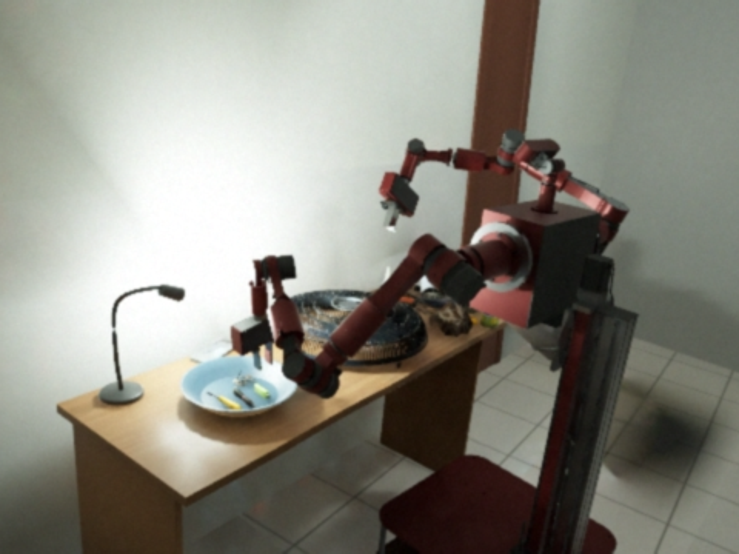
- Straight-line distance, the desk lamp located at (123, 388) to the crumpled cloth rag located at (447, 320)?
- 106 cm
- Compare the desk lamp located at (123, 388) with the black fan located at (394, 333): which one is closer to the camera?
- The desk lamp
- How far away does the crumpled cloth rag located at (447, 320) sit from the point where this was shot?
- 219 cm
